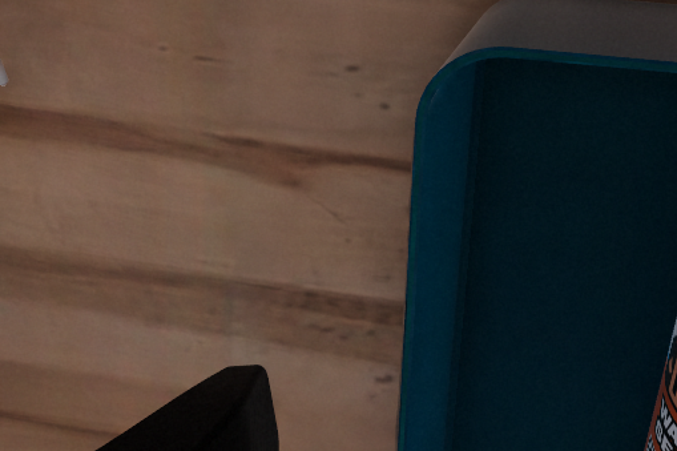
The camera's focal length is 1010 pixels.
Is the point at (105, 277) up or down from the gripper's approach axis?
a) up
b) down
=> b
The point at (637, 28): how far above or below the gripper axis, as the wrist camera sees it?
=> 18 millimetres up
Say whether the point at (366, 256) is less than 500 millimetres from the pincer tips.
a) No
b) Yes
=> b
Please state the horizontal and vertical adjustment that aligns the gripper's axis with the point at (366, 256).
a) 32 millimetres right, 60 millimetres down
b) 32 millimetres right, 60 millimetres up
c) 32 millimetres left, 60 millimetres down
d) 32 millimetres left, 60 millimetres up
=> c
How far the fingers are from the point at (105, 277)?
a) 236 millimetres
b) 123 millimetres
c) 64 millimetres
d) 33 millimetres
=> a
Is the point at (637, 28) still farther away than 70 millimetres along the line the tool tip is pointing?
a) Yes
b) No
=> a
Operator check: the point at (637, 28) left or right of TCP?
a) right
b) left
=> a
